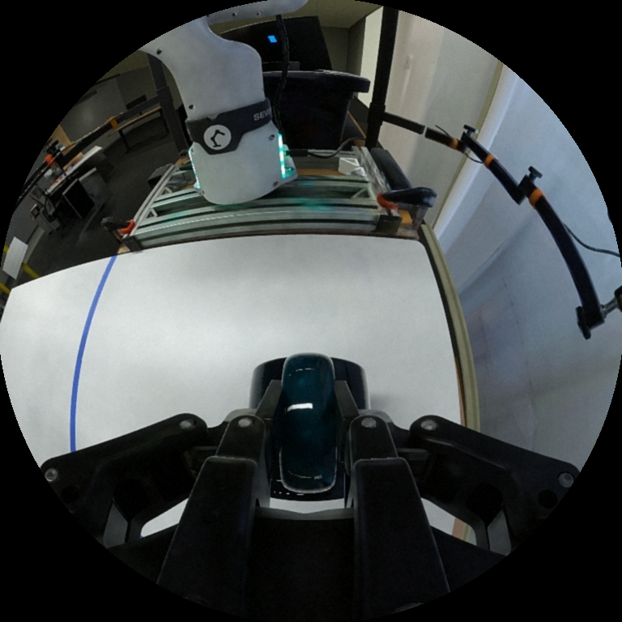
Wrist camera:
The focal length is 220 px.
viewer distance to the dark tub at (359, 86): 0.270 m
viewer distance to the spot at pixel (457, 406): 0.214 m
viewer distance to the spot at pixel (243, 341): 0.251 m
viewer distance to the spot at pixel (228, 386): 0.228 m
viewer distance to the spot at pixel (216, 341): 0.251 m
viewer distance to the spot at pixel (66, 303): 0.273 m
